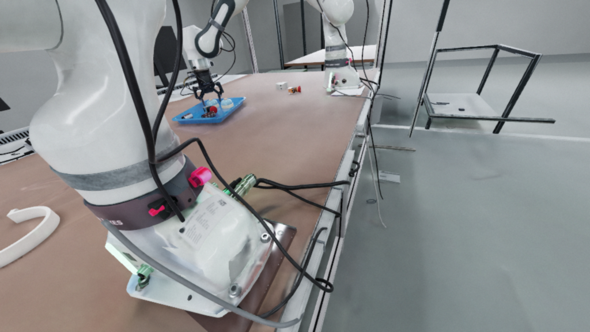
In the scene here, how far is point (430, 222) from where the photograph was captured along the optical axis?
3.891 feet

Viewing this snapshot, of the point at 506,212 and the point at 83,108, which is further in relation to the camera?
the point at 506,212

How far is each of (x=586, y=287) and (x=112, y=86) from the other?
172.0 centimetres

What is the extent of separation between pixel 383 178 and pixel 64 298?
162.2 cm

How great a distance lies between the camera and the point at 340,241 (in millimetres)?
963

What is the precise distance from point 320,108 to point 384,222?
84.4cm

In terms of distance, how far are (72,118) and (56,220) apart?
47.2cm

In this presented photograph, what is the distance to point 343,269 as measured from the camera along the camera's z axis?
1008 millimetres

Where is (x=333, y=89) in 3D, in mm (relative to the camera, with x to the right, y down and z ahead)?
(202, -399, 987)

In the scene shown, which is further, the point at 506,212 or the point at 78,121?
the point at 506,212

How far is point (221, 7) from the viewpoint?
77.9cm

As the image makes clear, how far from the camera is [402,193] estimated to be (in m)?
1.411

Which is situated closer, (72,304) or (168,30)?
(72,304)

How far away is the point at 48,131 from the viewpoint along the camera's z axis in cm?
16.1

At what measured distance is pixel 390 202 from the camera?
1350 mm

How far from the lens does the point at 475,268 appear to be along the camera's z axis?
0.948 meters

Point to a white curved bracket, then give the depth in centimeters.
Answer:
(37,234), 38.7 centimeters

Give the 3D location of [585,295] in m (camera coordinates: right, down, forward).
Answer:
(1.256, 0.559, 0.821)
